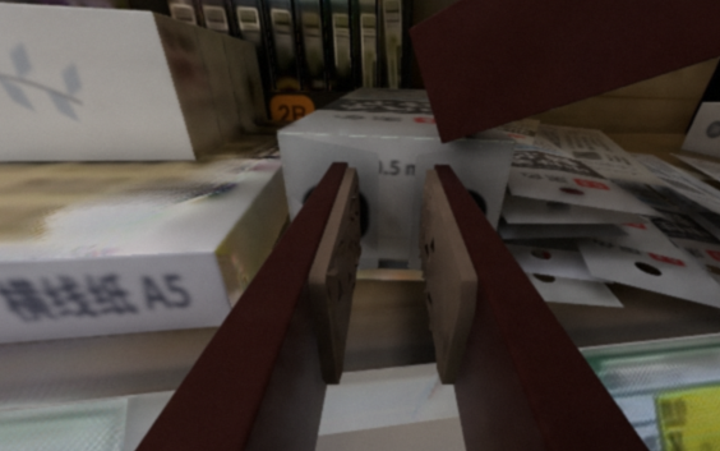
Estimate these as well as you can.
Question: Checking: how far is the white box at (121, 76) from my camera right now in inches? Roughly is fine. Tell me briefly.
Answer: The depth is 5in.

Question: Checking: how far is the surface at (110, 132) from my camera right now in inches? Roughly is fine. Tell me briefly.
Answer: The depth is 5in.

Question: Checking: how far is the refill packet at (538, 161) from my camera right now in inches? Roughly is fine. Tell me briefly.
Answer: The depth is 4in.

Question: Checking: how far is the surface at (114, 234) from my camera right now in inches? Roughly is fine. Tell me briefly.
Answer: The depth is 3in.

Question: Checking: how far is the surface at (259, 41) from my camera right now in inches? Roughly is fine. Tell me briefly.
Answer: The depth is 9in.

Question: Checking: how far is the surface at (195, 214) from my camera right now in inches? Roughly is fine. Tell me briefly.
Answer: The depth is 3in.

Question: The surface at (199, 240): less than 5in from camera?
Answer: yep

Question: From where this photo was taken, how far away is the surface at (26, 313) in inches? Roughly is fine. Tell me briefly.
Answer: The camera is 3in from the surface at (26, 313).

